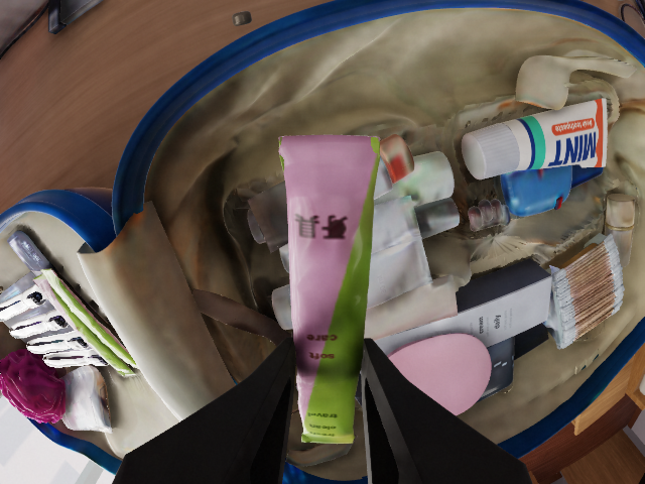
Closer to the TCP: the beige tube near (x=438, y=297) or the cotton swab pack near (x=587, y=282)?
beige tube

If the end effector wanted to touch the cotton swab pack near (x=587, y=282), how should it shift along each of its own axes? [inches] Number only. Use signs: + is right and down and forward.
(8.5, 0.9, 3.0)

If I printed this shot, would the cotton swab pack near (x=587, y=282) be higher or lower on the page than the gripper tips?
higher

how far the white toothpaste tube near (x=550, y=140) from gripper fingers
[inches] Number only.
8.1

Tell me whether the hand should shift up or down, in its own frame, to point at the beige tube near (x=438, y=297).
down

